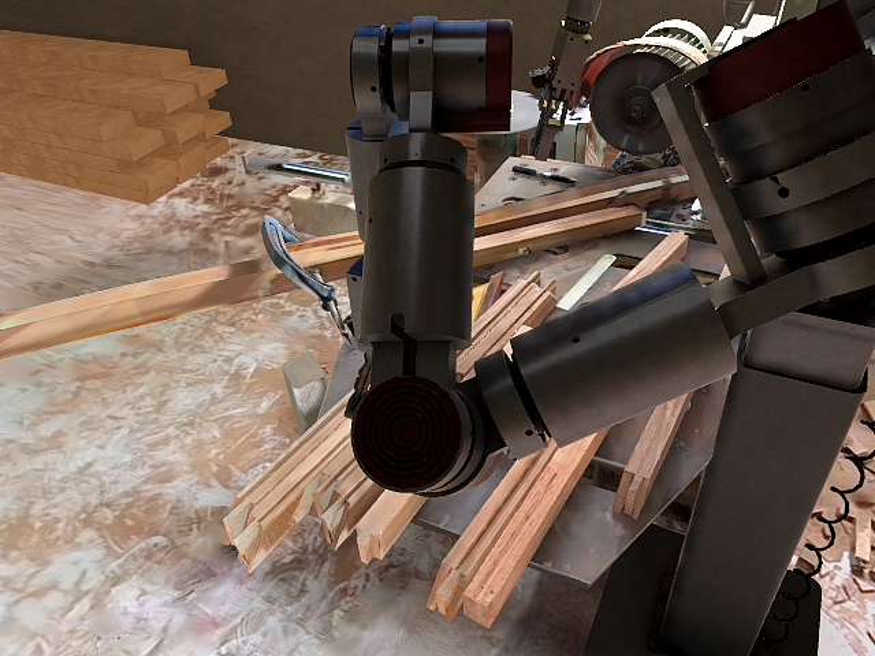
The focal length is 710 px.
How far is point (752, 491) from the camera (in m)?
1.08
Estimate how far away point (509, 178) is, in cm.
140.5
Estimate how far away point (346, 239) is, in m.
1.15
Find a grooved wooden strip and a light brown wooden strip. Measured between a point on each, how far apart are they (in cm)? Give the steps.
Grooved wooden strip: pixel (259, 545), depth ≈ 72.9 cm
Light brown wooden strip: pixel (555, 228), depth ≈ 118.3 cm
Gap across the image ≈ 54.7 cm
Depth gap = 118.3 - 72.9 = 45.4 cm
Distance = √(gap across the image² + depth gap²) = √(54.7² + 45.4²) = 71.1 cm
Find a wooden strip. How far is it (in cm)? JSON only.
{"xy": [483, 599], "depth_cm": 65.5}
